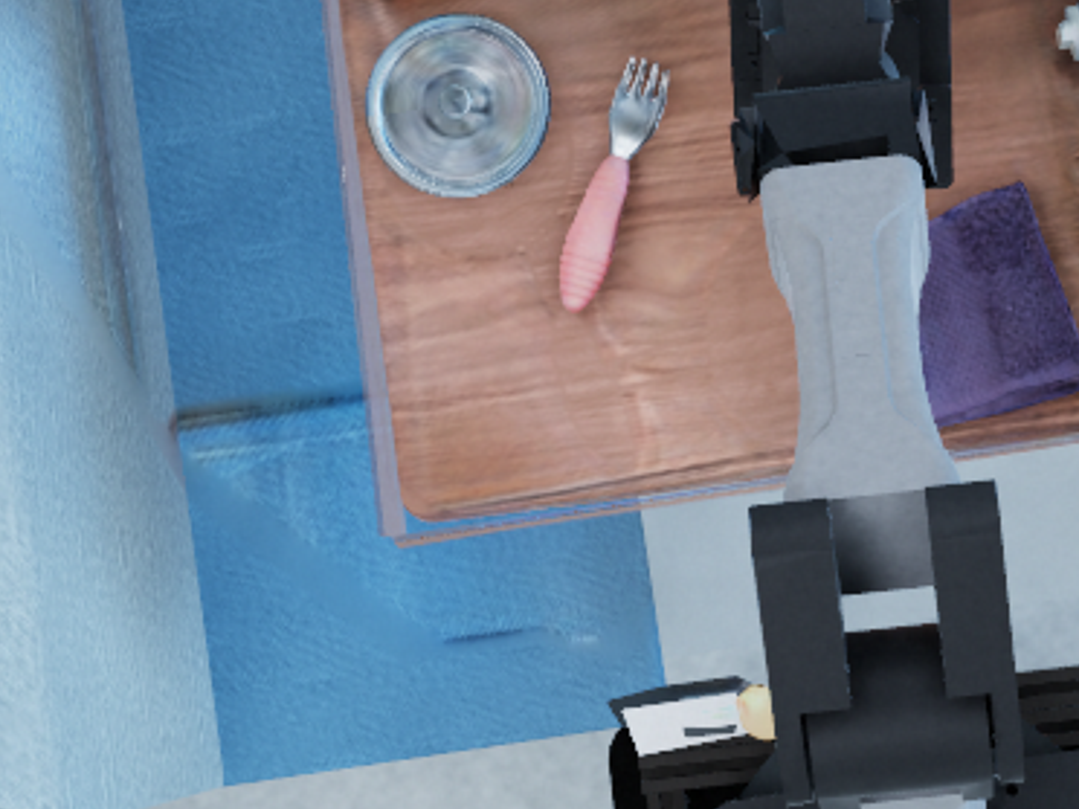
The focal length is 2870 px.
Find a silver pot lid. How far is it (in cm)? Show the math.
Location: (442, 85)
Edge pixels: (366, 104), (551, 104)
Size in the image = 551 - 366 = 185 px
Real size: about 9.6 cm
Depth = focal length * real size / size in the image = 2870 * 9.6 / 185 = 148.9 cm
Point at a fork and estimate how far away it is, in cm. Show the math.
Location: (627, 114)
Edge pixels: (568, 309), (641, 96)
Size in the image = sqrt((641 - 568)^2 + (309 - 96)^2) = 225 px
Real size: about 11.8 cm
Depth = focal length * real size / size in the image = 2870 * 11.8 / 225 = 150.5 cm
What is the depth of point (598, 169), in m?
1.476
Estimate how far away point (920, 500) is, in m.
1.039
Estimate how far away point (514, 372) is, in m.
1.480
